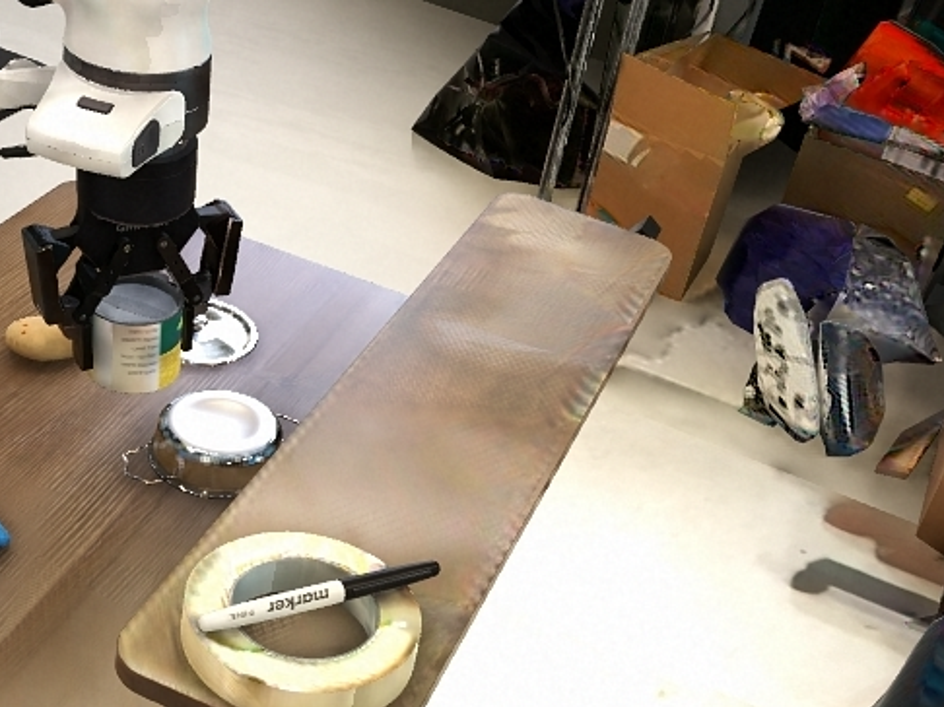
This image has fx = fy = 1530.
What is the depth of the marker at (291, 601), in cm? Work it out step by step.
Actual size ≈ 7.6 cm
Endpoints: (200, 625), (343, 589)
Size in pixels = √((343 - 200)² + (625 - 589)²) = 147 px
Depth = focal length × actual size / size in pixels = 1530 × 7.6 / 147 = 79.1 cm
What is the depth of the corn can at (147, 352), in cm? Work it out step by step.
Actual size ≈ 5.8 cm
Endpoints: (93, 352), (180, 352)
Size in pixels = 180 - 93 = 87 px
Depth = focal length × actual size / size in pixels = 1530 × 5.8 / 87 = 102.0 cm
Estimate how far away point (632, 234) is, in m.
1.227
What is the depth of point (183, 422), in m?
1.073
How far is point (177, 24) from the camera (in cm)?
88.5
